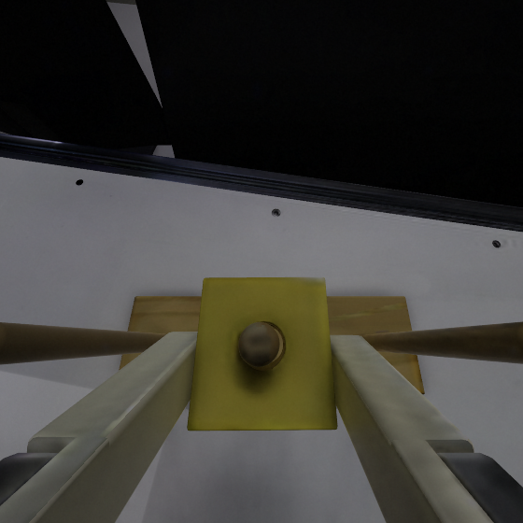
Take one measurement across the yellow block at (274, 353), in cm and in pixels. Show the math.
True span ≈ 4.9 cm
Endpoints: (195, 354), (331, 353)
Apparent span = √((331 − 195)² + (354 − 353)²) = 136 px
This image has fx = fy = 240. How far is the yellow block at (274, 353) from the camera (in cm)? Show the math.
Depth = focal length × true span / apparent span = 240 × 4.9 / 136 = 8.6 cm
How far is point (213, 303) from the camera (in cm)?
9.4
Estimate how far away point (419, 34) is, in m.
0.297
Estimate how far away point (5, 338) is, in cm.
8.0
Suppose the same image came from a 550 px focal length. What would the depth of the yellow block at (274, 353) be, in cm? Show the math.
Depth = focal length × true span / apparent span = 550 × 4.9 / 136 = 19.8 cm
